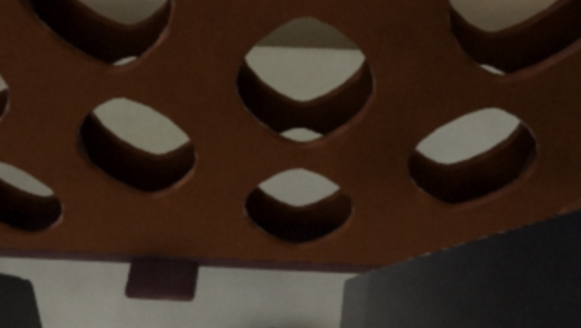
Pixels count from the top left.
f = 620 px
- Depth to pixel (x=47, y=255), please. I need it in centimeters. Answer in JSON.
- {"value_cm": 15.8}
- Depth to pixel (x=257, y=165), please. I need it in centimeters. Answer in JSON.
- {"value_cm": 12.8}
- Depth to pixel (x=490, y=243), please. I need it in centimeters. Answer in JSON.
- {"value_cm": 3.9}
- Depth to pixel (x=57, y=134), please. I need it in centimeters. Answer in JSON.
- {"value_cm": 12.2}
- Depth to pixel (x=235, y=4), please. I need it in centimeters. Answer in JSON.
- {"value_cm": 9.7}
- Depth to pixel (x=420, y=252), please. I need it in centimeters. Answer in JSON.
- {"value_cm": 15.1}
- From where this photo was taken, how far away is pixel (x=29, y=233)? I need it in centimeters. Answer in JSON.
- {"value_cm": 15.3}
